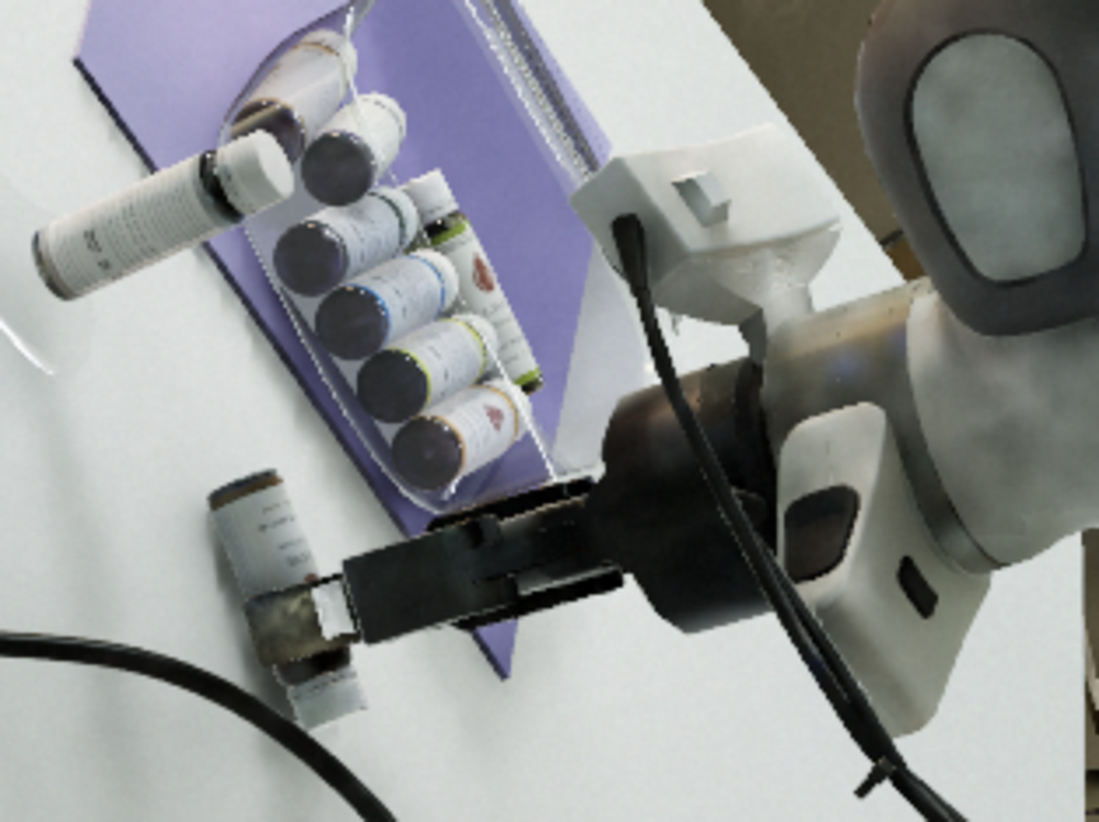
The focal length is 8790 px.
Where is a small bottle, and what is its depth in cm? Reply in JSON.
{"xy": [250, 540], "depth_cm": 262.7}
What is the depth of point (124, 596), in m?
2.568
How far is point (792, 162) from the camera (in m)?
2.599
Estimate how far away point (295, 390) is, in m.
2.734
